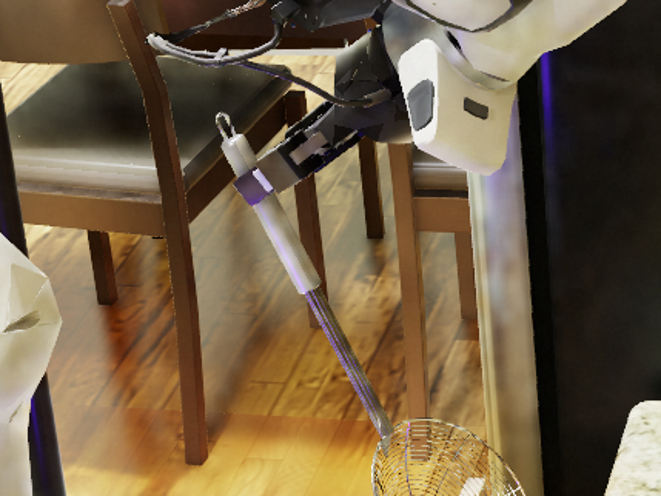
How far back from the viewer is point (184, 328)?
11.763 ft

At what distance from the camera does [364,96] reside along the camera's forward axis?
1612 mm

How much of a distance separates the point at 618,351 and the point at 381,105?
44.1 cm

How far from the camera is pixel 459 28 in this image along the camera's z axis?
151.0 cm

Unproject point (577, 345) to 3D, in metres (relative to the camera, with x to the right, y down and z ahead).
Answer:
(0.194, 0.077, 1.974)

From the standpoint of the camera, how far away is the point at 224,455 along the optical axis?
367.4cm

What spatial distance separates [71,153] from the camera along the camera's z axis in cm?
360.3

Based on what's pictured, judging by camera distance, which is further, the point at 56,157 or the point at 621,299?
the point at 56,157

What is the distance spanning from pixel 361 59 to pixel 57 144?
6.779 ft

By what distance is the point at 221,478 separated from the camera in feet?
11.867

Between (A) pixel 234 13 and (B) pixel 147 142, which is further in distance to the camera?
(B) pixel 147 142

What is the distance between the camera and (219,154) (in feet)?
11.846

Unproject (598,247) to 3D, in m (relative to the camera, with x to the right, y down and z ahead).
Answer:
(0.207, -0.001, 1.928)

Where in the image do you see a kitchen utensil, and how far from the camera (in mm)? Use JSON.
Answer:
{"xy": [290, 247], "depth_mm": 1725}

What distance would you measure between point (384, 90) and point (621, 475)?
1.358 ft

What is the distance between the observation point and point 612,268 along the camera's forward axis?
1934 millimetres

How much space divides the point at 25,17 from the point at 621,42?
1.666 m

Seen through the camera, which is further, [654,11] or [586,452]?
[586,452]
